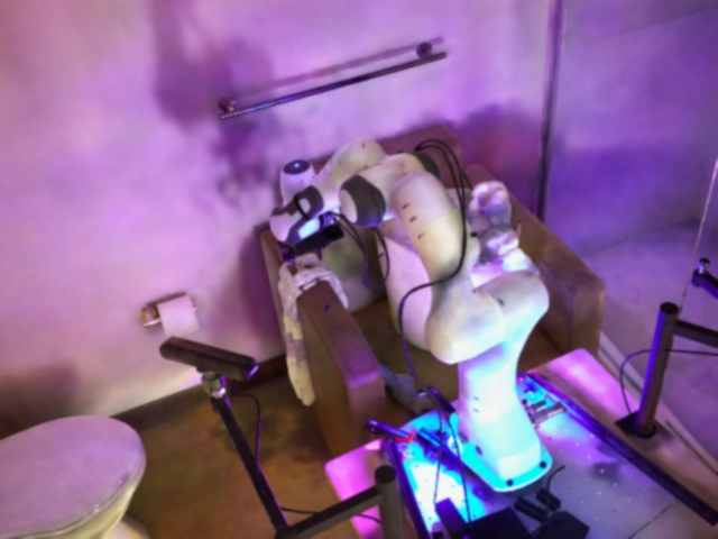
> What depth would a depth sensor at the camera report for the toilet paper roll @ (x=169, y=312)? Roughly is fine.
Estimated at 2.5 metres.
> What depth would a depth sensor at the camera report for the long thin rod @ (x=228, y=104)? Roughly is fine.
Estimated at 2.2 metres.
> What depth would a depth sensor at the camera report for point (x=242, y=155)? Roughly is fine.
Estimated at 2.4 metres.
> What depth would a depth sensor at the camera report for point (x=453, y=445)? Roughly is fine.
Estimated at 1.7 metres.
> What depth would a depth sensor at the camera report for point (x=194, y=93)? Roughly is fine.
Estimated at 2.2 metres.
> What depth would a depth sensor at the camera report for point (x=406, y=63)? Roughly is fine.
Estimated at 2.3 metres.
> What distance is point (x=508, y=42) from the camera at? Roughly is fine.
Estimated at 2.5 metres.
> Give me the depth of point (x=284, y=144). Roughly is fine.
Around 2.4 metres.
